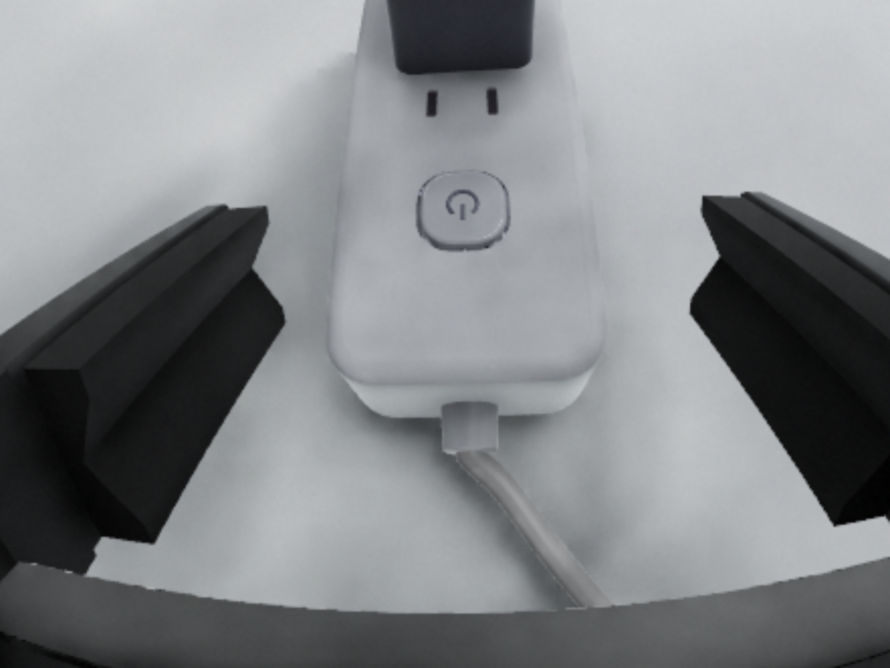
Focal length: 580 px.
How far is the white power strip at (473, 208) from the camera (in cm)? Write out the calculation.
Real size ~ 4.9 cm
Endpoints: (335, 215), (593, 202)
Size in the image = sqrt((593 - 335)**2 + (215 - 202)**2) = 258 px
Distance from the camera = focal length * real size / size in the image = 580 * 4.9 / 258 = 11.0 cm
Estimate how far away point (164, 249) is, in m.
0.070
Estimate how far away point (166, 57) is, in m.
0.167
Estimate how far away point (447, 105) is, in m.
0.116
